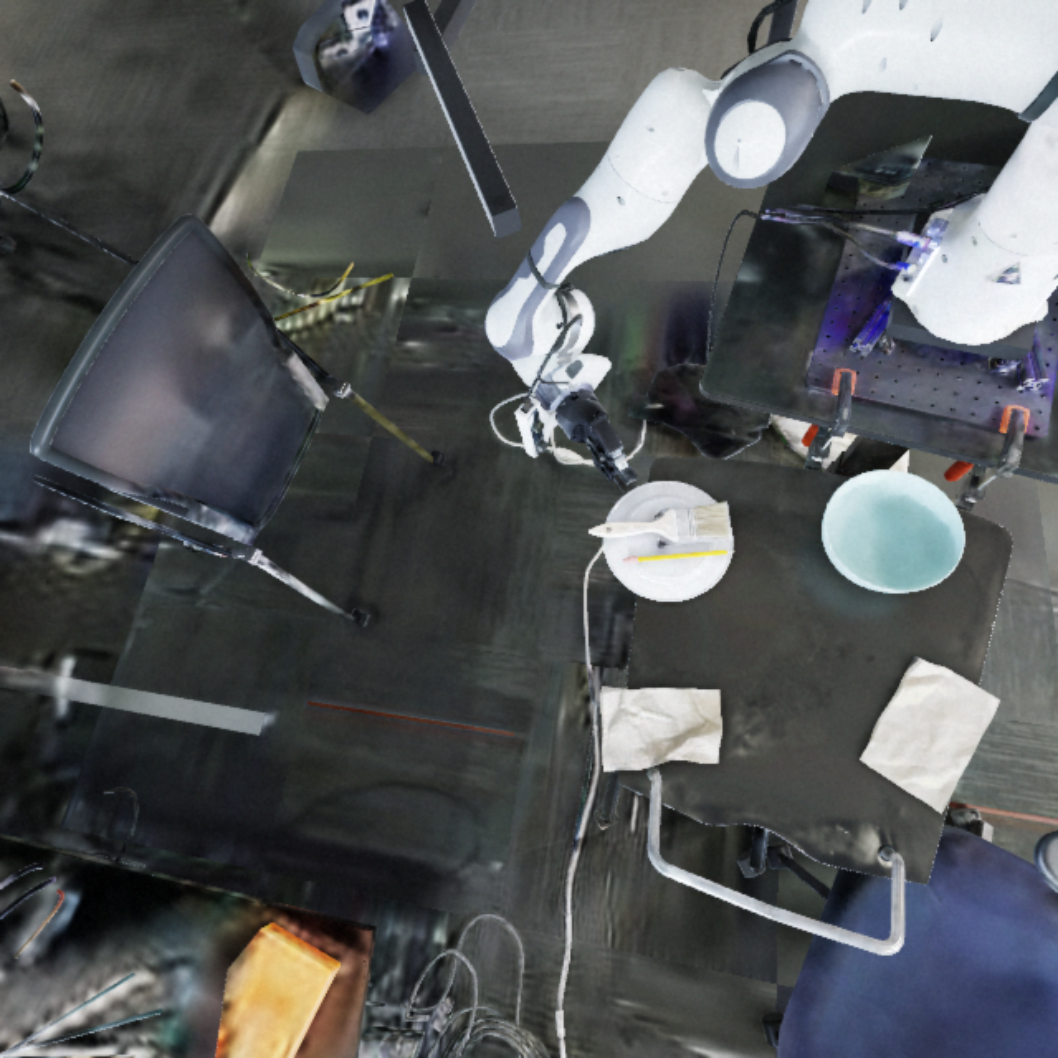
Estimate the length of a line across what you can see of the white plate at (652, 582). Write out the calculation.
Real span ≈ 16.8 cm
Edge pixels: (606, 560), (722, 575)
Apparent span = √((722 - 606)² + (575 - 560)²) = 117 px
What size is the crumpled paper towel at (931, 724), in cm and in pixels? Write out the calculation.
Real span ≈ 16.5 cm
Edge pixels: (899, 786), (958, 675)
Apparent span = √((958 - 899)² + (786 - 675)²) = 126 px
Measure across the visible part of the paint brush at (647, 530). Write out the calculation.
Real span ≈ 19.1 cm
Edge pixels: (600, 536), (730, 521)
Apparent span = √((730 - 600)² + (536 - 521)²) = 131 px
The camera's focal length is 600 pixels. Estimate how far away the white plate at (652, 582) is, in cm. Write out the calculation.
Depth = focal length · real span / apparent span = 600 · 16.8 / 117 = 86.2 cm
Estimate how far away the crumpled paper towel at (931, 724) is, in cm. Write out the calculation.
Depth = focal length · real span / apparent span = 600 · 16.5 / 126 = 78.6 cm
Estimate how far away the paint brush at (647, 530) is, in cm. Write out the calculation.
Depth = focal length · real span / apparent span = 600 · 19.1 / 131 = 87.5 cm
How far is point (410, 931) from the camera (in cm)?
140.3
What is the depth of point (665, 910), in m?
1.34
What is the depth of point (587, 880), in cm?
138.4
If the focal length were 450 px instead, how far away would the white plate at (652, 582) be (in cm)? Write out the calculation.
Depth = focal length · real span / apparent span = 450 · 16.8 / 117 = 64.6 cm
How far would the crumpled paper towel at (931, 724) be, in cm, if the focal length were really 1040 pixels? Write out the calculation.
Depth = focal length · real span / apparent span = 1040 · 16.5 / 126 = 136.2 cm
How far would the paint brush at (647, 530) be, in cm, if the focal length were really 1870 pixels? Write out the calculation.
Depth = focal length · real span / apparent span = 1870 · 19.1 / 131 = 272.6 cm
